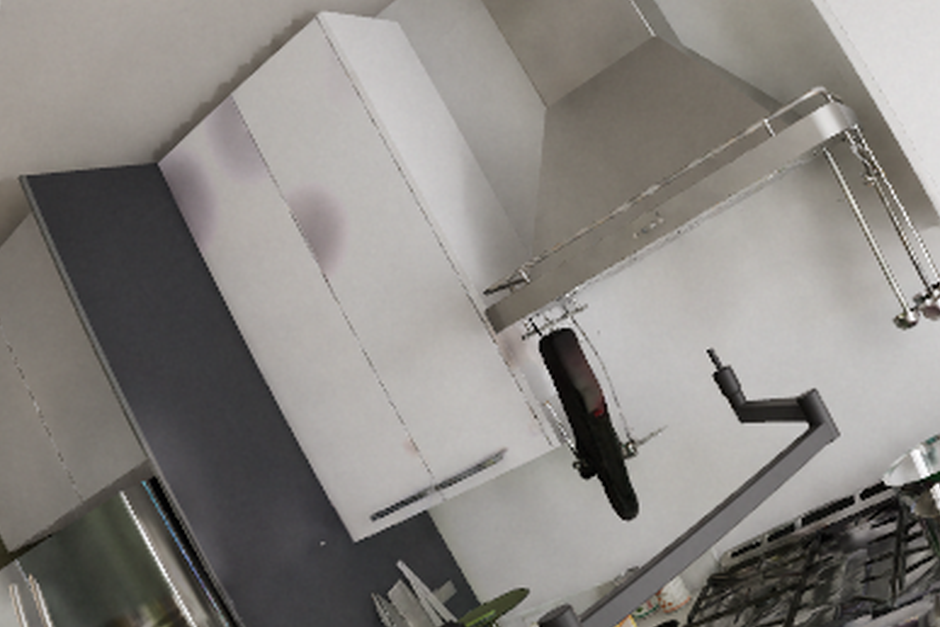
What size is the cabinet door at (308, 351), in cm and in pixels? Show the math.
Actual span ≈ 106.1 cm
Opposite edges: (192, 131), (398, 522)
Span in pixels = √((398 - 192)² + (522 - 131)²) = 442 px
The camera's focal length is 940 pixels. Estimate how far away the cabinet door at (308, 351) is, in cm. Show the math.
Distance from the camera = focal length × actual span / span in pixels = 940 × 106.1 / 442 = 225.6 cm
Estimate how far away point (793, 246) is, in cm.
194.2
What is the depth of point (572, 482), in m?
2.284
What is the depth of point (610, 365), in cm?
218.4
